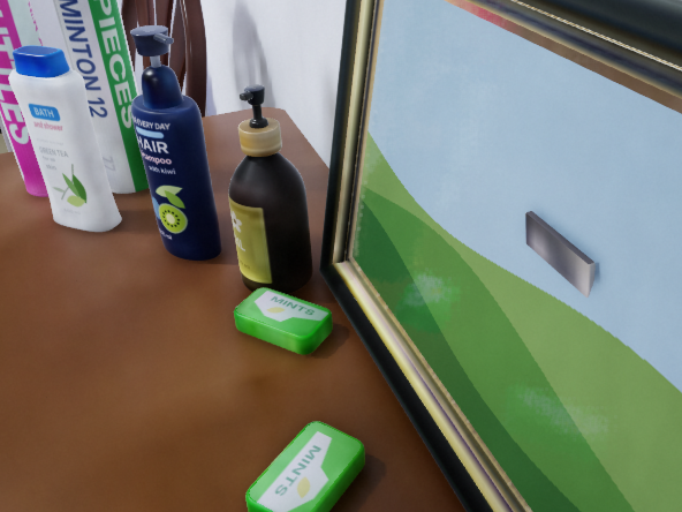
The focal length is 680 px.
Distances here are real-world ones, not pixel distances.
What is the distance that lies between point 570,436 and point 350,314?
29.3cm

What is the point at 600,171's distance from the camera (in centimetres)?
33.2

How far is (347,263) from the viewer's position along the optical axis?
681 mm

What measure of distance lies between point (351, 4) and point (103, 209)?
1.313 feet

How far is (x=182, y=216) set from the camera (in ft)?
2.363

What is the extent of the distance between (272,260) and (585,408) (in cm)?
37.1

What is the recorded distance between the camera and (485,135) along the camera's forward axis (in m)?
0.426

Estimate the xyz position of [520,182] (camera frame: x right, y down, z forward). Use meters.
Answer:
(0.108, -0.044, 0.396)

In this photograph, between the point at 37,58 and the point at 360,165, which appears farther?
the point at 37,58

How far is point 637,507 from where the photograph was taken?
13.04 inches

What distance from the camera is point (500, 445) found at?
446 mm

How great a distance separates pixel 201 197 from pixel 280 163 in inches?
4.71

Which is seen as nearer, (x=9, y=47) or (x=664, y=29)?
(x=664, y=29)

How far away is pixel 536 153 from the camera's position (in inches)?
14.93

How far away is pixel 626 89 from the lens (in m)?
0.311

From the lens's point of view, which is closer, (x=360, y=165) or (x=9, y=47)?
(x=360, y=165)

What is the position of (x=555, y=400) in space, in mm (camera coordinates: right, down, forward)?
(126, 84, 385)
